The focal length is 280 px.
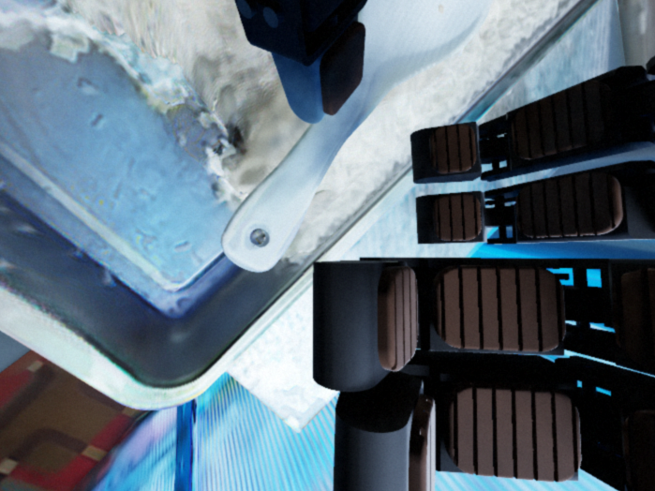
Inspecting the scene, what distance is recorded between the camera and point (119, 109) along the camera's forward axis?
15.6cm

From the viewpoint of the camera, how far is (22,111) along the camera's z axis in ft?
0.456

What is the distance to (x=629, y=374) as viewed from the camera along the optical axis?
0.066 meters

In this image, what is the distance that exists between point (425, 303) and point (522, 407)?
2.6cm

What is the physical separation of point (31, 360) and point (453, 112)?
0.925 m

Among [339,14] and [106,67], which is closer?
[339,14]

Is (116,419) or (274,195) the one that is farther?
(116,419)

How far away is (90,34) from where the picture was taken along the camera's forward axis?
144 millimetres

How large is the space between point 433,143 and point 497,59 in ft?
0.573

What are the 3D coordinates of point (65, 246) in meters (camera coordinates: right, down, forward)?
(-0.154, 0.000, 0.158)

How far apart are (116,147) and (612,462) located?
0.234 meters

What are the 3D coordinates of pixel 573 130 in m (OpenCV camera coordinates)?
(0.072, -0.034, 0.084)

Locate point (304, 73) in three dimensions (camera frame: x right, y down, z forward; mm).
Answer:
(-6, -46, 72)

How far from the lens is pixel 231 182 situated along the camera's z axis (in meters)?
0.186

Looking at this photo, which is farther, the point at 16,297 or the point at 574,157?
the point at 16,297

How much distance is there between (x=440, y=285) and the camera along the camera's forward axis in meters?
0.063

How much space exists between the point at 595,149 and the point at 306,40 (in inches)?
3.41

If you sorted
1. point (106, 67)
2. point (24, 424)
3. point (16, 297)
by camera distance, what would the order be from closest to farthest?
point (16, 297)
point (106, 67)
point (24, 424)

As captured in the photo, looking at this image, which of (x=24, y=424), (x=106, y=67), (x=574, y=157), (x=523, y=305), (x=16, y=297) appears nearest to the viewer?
(x=523, y=305)

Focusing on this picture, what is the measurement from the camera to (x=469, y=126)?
0.106 m

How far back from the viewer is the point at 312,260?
0.586 feet

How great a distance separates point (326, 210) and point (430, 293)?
0.121 m

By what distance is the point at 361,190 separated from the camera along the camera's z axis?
7.33 inches
